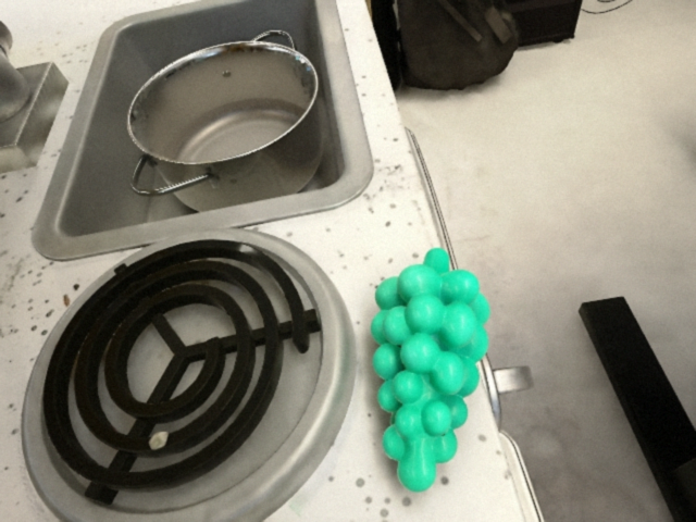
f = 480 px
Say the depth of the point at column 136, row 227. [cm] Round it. 25 cm
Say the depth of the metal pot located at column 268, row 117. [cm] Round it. 40 cm
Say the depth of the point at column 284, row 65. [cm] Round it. 36 cm
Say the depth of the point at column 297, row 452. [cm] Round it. 16 cm
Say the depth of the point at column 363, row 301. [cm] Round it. 21 cm
